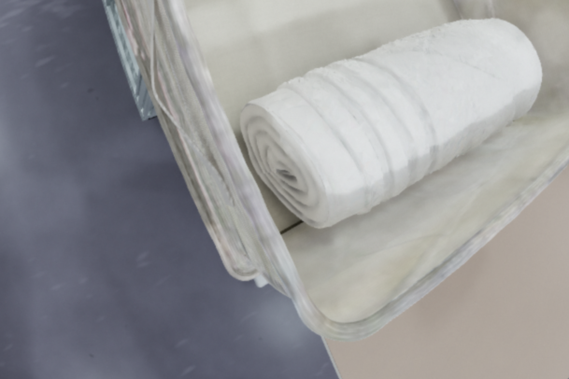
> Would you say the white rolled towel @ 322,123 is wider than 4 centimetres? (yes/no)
Yes.
